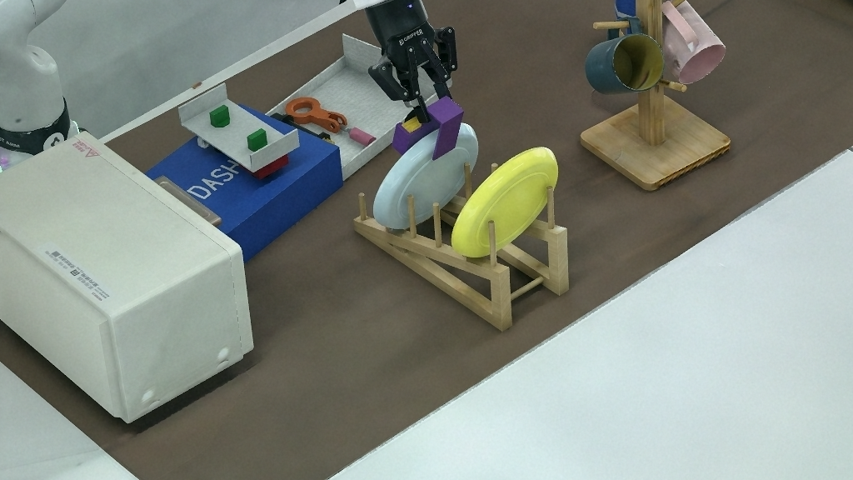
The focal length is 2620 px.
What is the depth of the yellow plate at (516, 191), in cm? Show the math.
Actual size: about 18.1 cm
Opposite edges: (457, 252), (554, 155)
Size in the image = sqrt((554 - 457)^2 + (252 - 155)^2) = 137 px
Depth = focal length * actual size / size in the image = 2620 * 18.1 / 137 = 346.1 cm
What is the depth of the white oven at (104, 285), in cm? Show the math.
Actual size: about 28.6 cm
Opposite edges: (44, 356), (185, 191)
Size in the image = sqrt((185 - 44)^2 + (356 - 191)^2) = 217 px
Depth = focal length * actual size / size in the image = 2620 * 28.6 / 217 = 345.3 cm
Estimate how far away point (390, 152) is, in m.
3.839
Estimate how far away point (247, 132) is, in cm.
370.2
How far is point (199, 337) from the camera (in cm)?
338.3
